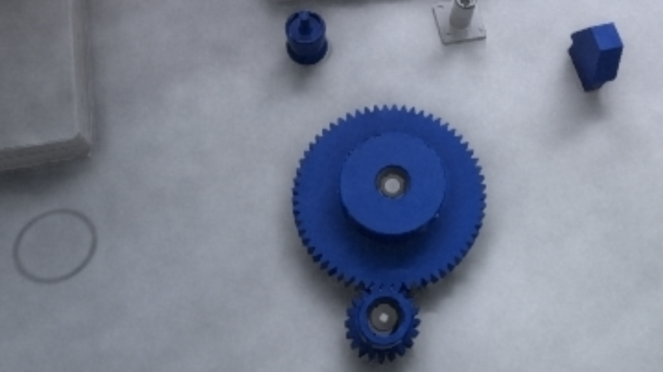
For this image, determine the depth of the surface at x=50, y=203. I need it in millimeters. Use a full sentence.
The estimated depth of the surface at x=50, y=203 from the camera is 240 millimetres.

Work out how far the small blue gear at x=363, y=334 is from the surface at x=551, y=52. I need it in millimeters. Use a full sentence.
Going straight from the small blue gear at x=363, y=334 to the surface at x=551, y=52 covers 127 millimetres.

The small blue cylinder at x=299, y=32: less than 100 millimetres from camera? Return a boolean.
false

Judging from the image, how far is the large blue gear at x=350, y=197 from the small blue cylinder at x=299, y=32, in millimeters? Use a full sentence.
The Euclidean distance from the large blue gear at x=350, y=197 to the small blue cylinder at x=299, y=32 measures 64 millimetres.

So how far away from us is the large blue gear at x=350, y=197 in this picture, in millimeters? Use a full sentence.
The distance between the lens and the large blue gear at x=350, y=197 is 216 millimetres.

